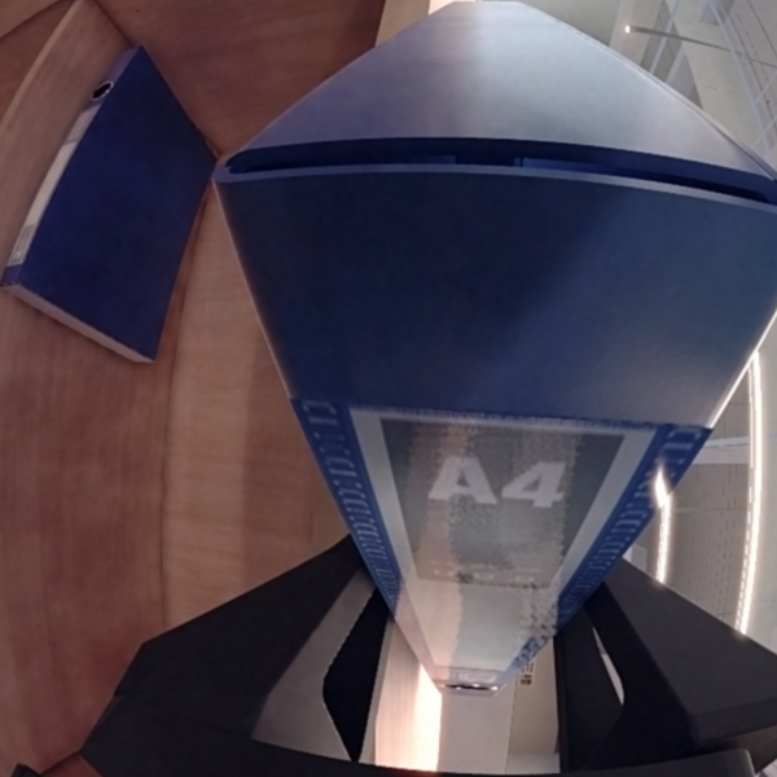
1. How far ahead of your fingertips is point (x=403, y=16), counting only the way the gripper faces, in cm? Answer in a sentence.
Counting only the direction the gripper points, point (x=403, y=16) is ahead of the jaw tips by 15.2 cm.
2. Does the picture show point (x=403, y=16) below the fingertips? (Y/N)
N.
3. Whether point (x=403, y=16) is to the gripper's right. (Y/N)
N
